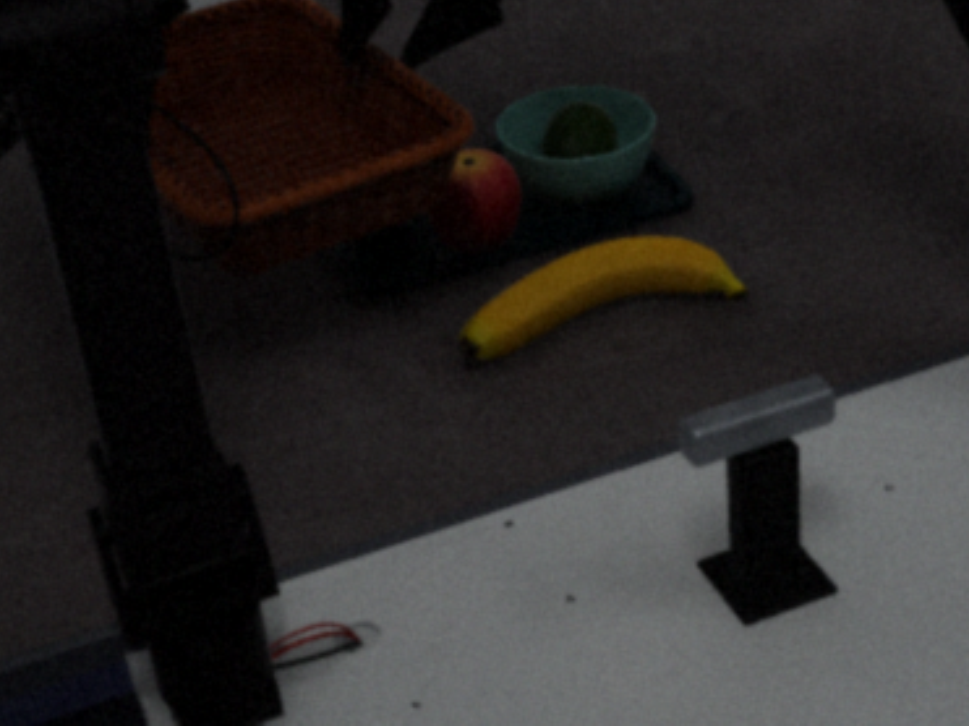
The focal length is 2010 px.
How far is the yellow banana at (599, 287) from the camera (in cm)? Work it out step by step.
Real size: about 18.4 cm
Edges: (470, 318), (723, 259)
Size in the image = sqrt((723 - 470)^2 + (318 - 259)^2) = 260 px
Depth = focal length * real size / size in the image = 2010 * 18.4 / 260 = 142.2 cm
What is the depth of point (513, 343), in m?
1.339
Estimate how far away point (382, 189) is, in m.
1.262
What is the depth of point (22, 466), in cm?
127.0
